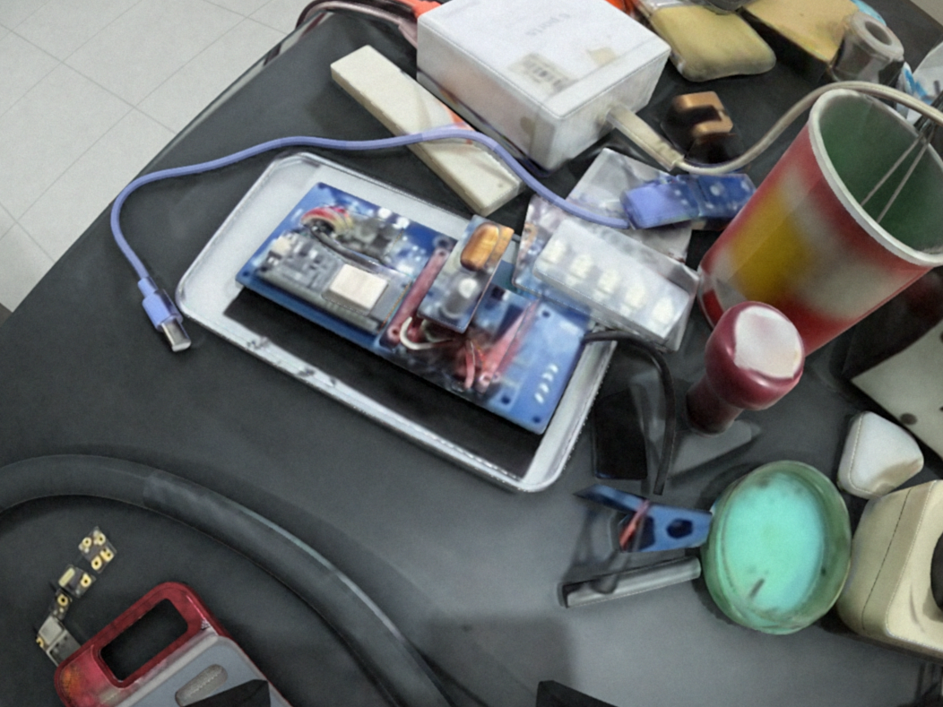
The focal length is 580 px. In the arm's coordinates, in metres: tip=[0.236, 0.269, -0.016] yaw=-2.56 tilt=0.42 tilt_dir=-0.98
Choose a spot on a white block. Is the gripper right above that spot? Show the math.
White block: at (392, 85)
Where the gripper would land: (403, 681)
Error right in the image ≈ -0.006 m
Error up in the image ≈ 0.254 m
Image right, in the arm's axes = (cos(yaw), sin(yaw)) = (cos(-2.56), sin(-2.56)) = (-0.836, -0.549)
Image up, in the arm's axes = (-sin(yaw), cos(yaw)) = (0.549, -0.836)
Move = error right * image right + error up * image up = -0.006 * (-0.836, -0.549) + 0.254 * (0.549, -0.836) = (0.144, -0.209) m
Target = tip + move = (0.236, 0.269) + (0.144, -0.209) = (0.380, 0.060) m
Distance to move = sqrt(0.144^2 + (-0.209)^2) = 0.254 m
Lined up (within 0.02 m)? 0.254 >= 0.02, so no
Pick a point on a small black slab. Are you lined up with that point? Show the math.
Small black slab: at (608, 422)
Where the gripper would land: (403, 681)
Error right in the image ≈ 0.077 m
Error up in the image ≈ 0.088 m
Image right, in the arm's axes = (cos(yaw), sin(yaw)) = (cos(-2.56), sin(-2.56)) = (-0.836, -0.549)
Image up, in the arm's axes = (-sin(yaw), cos(yaw)) = (0.549, -0.836)
Move = error right * image right + error up * image up = 0.077 * (-0.836, -0.549) + 0.088 * (0.549, -0.836) = (-0.016, -0.116) m
Target = tip + move = (0.236, 0.269) + (-0.016, -0.116) = (0.220, 0.153) m
Distance to move = sqrt((-0.016)^2 + (-0.116)^2) = 0.117 m
Lined up (within 0.02 m)? 0.117 >= 0.02, so no
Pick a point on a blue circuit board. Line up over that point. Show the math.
Blue circuit board: at (407, 279)
Where the gripper would land: (403, 681)
Error right in the image ≈ 0.001 m
Error up in the image ≈ 0.144 m
Image right, in the arm's axes = (cos(yaw), sin(yaw)) = (cos(-2.56), sin(-2.56)) = (-0.836, -0.549)
Image up, in the arm's axes = (-sin(yaw), cos(yaw)) = (0.549, -0.836)
Move = error right * image right + error up * image up = 0.001 * (-0.836, -0.549) + 0.144 * (0.549, -0.836) = (0.078, -0.121) m
Target = tip + move = (0.236, 0.269) + (0.078, -0.121) = (0.314, 0.148) m
Distance to move = sqrt(0.078^2 + (-0.121)^2) = 0.144 m
Lined up before the move (within 0.02 m)? 0.144 >= 0.02, so no
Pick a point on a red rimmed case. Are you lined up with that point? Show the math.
Red rimmed case: at (93, 697)
Where the gripper would land: (403, 681)
Error right in the image ≈ -0.116 m
Error up in the image ≈ -0.024 m
Image right, in the arm's axes = (cos(yaw), sin(yaw)) = (cos(-2.56), sin(-2.56)) = (-0.836, -0.549)
Image up, in the arm's axes = (-sin(yaw), cos(yaw)) = (0.549, -0.836)
Move = error right * image right + error up * image up = -0.116 * (-0.836, -0.549) + (-0.024) * (0.549, -0.836) = (0.084, 0.084) m
Target = tip + move = (0.236, 0.269) + (0.084, 0.084) = (0.320, 0.353) m
Distance to move = sqrt(0.084^2 + 0.084^2) = 0.119 m
Lined up (within 0.02 m)? 0.119 >= 0.02, so no
